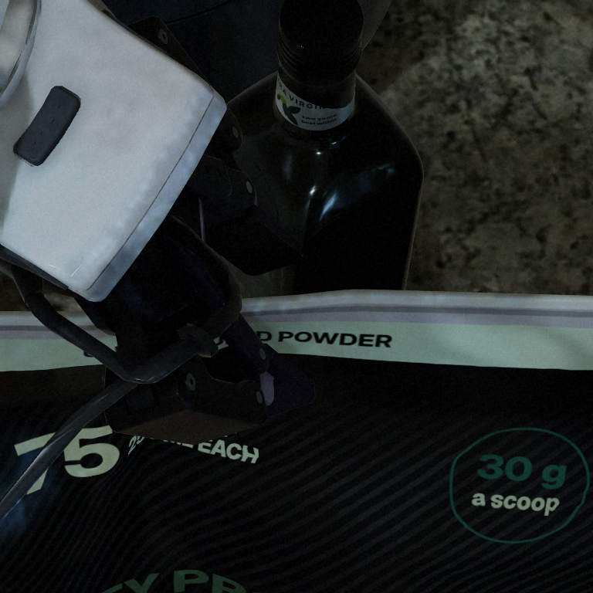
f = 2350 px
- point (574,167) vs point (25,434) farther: point (574,167)
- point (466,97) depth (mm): 1214
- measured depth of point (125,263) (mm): 601
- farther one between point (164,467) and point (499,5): point (499,5)
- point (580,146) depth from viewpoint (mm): 1203
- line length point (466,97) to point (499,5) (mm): 61
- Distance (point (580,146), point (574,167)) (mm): 14
